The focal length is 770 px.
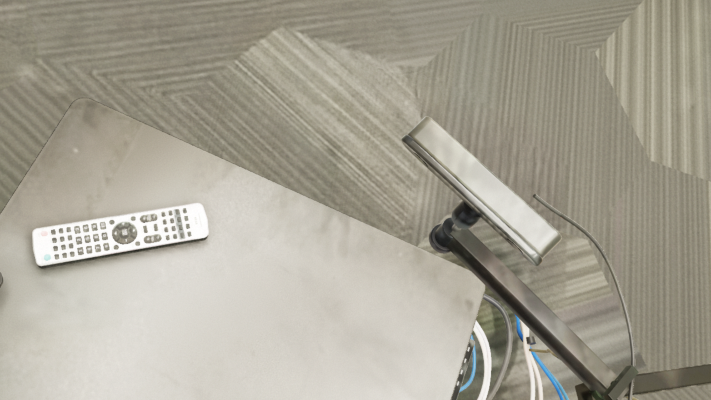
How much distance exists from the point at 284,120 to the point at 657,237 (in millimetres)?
1098

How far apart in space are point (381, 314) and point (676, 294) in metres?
1.417

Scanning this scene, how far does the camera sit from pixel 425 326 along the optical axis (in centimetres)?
100.5

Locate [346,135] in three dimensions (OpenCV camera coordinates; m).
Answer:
(-0.023, -0.172, 2.062)

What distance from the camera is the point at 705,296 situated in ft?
7.044

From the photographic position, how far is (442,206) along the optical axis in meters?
2.052

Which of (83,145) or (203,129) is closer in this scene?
(83,145)

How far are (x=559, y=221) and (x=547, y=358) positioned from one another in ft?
1.263

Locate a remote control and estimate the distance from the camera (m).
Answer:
[161,233], 0.946 m

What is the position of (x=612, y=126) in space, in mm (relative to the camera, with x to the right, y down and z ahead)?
(763, -218, 2293)

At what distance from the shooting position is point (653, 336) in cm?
205.9

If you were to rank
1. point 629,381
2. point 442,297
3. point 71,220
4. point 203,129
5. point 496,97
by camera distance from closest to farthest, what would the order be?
point 629,381 → point 71,220 → point 442,297 → point 203,129 → point 496,97

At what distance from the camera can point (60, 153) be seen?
0.977 metres

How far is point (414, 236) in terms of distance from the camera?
1998 mm

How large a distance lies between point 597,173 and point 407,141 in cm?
162.2

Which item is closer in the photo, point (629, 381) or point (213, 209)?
point (629, 381)

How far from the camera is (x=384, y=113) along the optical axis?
6.940ft

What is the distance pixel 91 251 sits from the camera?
3.009 ft
